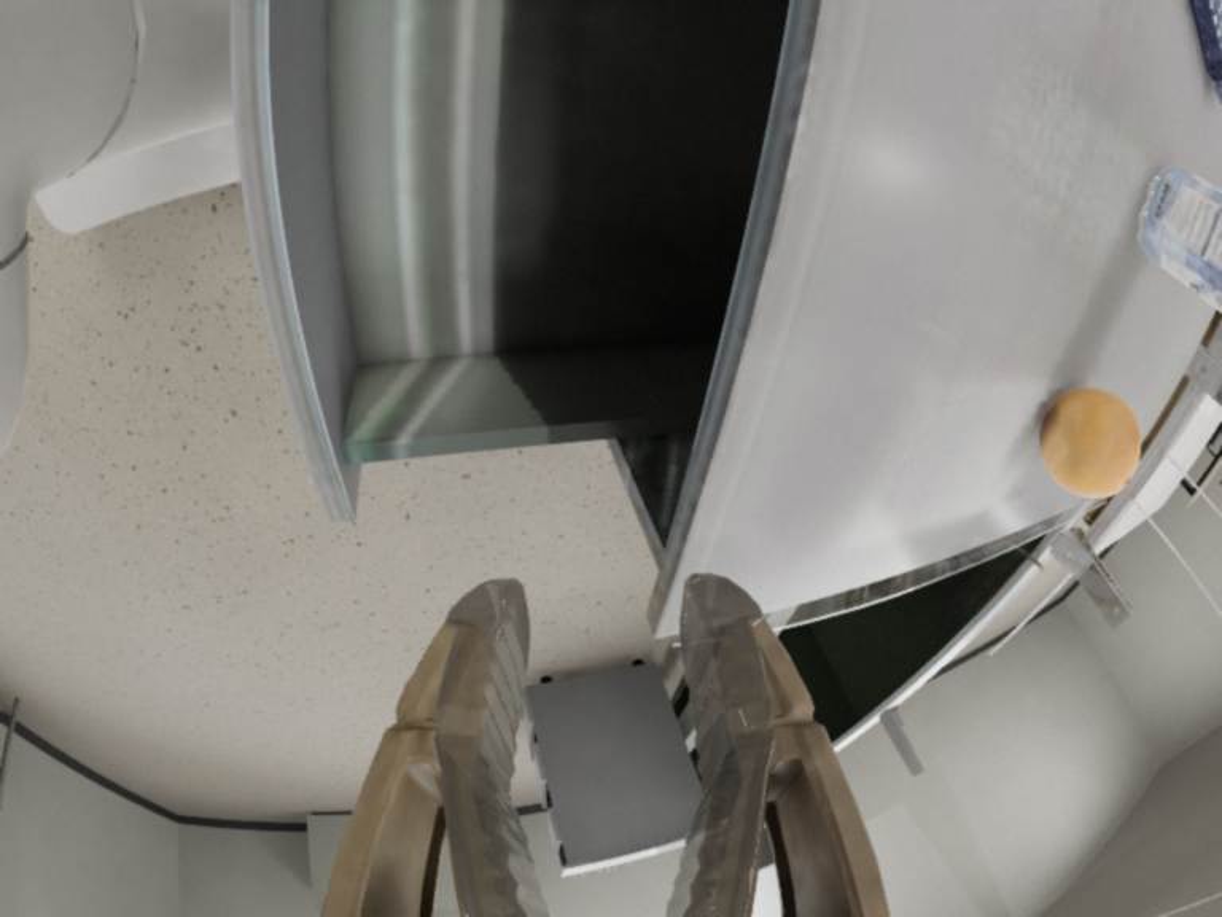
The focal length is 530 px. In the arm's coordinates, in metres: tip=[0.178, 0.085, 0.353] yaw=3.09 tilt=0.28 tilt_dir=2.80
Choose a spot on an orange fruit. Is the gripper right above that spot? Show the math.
Orange fruit: pixel (1095, 454)
Going straight down, the gripper lands at: (497, 225)
Error right in the picture ≈ 0.295 m
Error up in the picture ≈ -0.034 m
Picture right, in the arm's axes = (cos(yaw), sin(yaw)) = (cos(3.09), sin(3.09)) = (-0.999, 0.052)
Picture up, in the arm's axes = (-sin(yaw), cos(yaw)) = (-0.052, -0.999)
Move = error right × picture right + error up × picture up = 0.295 × (-0.999, 0.052) + (-0.034) × (-0.052, -0.999) = (-0.293, 0.049) m
Target = tip + move = (0.178, 0.085) + (-0.293, 0.049) = (-0.115, 0.134) m
Length of the move = √((-0.293)² + 0.049²) = 0.297 m
Lined up (within 0.02 m)? 0.297 ≥ 0.02, so no
